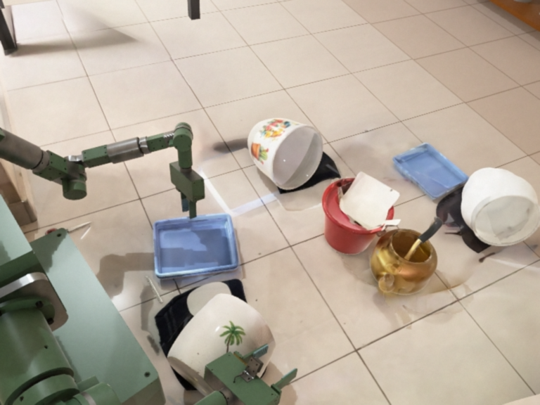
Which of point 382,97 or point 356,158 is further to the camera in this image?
point 382,97

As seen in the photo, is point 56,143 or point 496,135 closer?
point 56,143

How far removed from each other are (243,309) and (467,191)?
37.11 inches

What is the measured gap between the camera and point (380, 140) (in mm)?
1937

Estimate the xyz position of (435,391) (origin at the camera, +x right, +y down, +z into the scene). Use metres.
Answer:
(0.467, 0.534, 1.250)

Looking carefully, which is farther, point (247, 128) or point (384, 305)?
point (247, 128)

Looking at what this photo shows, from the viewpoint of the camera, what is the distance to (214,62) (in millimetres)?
2222

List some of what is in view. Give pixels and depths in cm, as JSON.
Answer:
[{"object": "white pot", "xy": [287, 159], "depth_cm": 177.4}, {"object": "gold kettle", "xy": [401, 261], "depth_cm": 135.7}, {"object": "white sheet", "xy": [362, 205], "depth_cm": 144.6}, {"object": "blue plastic tray", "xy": [429, 175], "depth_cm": 181.9}]

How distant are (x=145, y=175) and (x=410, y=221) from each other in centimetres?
101.6

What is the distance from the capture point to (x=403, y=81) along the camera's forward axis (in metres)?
2.253

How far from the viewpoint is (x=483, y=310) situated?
143.3 centimetres

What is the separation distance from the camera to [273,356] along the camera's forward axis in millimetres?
1277

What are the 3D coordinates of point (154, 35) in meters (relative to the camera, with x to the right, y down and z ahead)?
(-0.609, -0.880, 2.335)

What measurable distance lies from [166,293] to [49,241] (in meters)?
0.376

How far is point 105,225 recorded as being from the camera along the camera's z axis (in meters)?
1.523

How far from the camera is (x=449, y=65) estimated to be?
7.848ft

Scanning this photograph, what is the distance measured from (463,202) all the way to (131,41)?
1.774 metres

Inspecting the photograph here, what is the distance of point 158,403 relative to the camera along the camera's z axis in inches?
42.88
